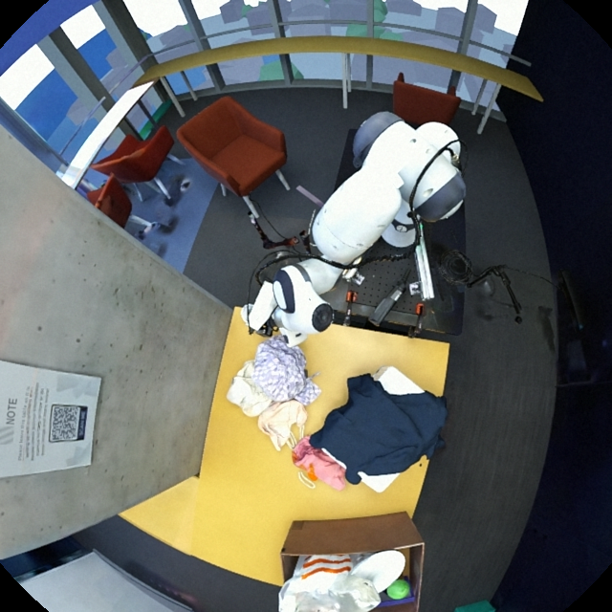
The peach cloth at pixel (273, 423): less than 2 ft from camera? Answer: No
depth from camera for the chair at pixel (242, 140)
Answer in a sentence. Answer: The depth at the chair at pixel (242, 140) is 6.1 ft.
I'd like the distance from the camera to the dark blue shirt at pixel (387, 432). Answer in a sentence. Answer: From where the picture was taken, the dark blue shirt at pixel (387, 432) is about 2.6 ft away.
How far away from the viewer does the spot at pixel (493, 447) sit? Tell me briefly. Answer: The spot at pixel (493, 447) sits 4.7 ft from the camera.
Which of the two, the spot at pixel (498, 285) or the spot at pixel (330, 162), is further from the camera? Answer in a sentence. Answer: Comparing how far the spot at pixel (498, 285) and the spot at pixel (330, 162) are from the camera, the farther is the spot at pixel (330, 162).
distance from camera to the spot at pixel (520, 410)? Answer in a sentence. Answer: Measured from the camera, the spot at pixel (520, 410) is 4.8 ft away.
